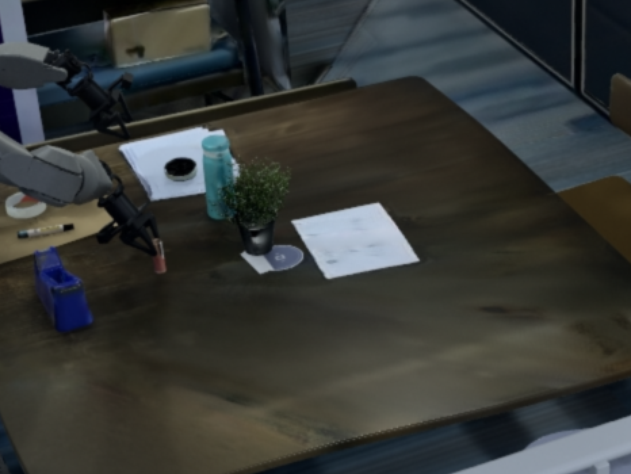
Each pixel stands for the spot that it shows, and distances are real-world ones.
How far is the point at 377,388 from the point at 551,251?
25.24 inches

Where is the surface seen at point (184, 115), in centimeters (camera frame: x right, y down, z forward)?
(-34.4, -32.0, 451.6)

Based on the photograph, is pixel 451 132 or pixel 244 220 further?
pixel 451 132

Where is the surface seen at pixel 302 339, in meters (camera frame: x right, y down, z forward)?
(-0.028, 0.219, 3.644)

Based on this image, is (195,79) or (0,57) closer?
(0,57)

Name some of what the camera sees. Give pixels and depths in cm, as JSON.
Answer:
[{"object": "white paper sheet", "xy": [332, 234], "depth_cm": 399.6}, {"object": "beige box", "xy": [127, 30], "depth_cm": 545.5}, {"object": "potted green plant", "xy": [252, 222], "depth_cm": 385.5}, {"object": "blue tape dispenser", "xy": [60, 283], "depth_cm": 383.2}]

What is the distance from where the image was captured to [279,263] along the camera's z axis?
12.808 ft

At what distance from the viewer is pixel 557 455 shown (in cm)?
212.0

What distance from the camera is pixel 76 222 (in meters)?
4.107

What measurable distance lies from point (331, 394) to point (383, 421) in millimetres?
144

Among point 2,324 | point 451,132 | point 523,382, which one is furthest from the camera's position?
point 451,132

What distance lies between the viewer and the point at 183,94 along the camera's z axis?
18.497 ft

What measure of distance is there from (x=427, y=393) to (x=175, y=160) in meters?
1.126

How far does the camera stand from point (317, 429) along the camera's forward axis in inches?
132.72

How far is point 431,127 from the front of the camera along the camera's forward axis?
14.507ft

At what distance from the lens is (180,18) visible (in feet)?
18.067

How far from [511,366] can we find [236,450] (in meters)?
0.608

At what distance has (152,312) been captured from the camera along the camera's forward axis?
3767mm
